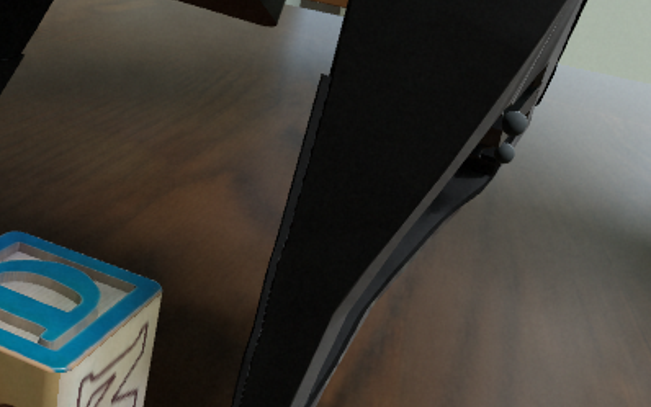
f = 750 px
Depth reading at the alphabet block located at column 4, row 362? Answer in cm.
=> 9.3 cm.
So how far away from us is the point at column 424, row 170 in this picture? Answer in cm.
=> 7.6 cm.
Does the camera see the point at column 54, row 125 at a greater distance than the point at column 345, row 61?
=> Yes.
How far do you reckon the alphabet block located at column 4, row 362 is from the point at column 195, row 133? Answer in cm.
=> 21.3 cm.
Looking from the camera, how much further away is the point at column 146, row 97 than the point at column 475, row 296? Answer in cm.
=> 11.9 cm.
